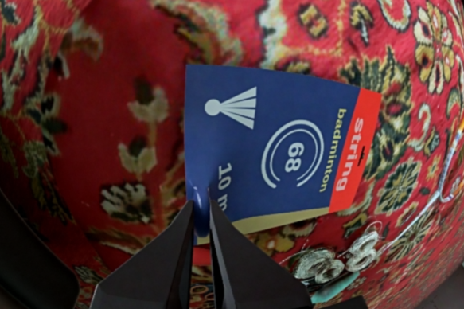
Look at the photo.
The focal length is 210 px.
Q: Where along the depth axis is the white string coils at <364, 250>, counting from the camera (centimeters)? Format: JSON
A: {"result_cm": 21.5}
Q: Find the left/right offset of the white string coils at <364, 250> relative to the tips of the gripper. (Unit: centimeters) Format: JSON Count left as positive.
A: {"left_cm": -21.7}
Q: Before grasping, in my camera's picture, do I need to go up or down to point straight at the white string coils at <364, 250>? Format: JSON
A: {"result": "down"}
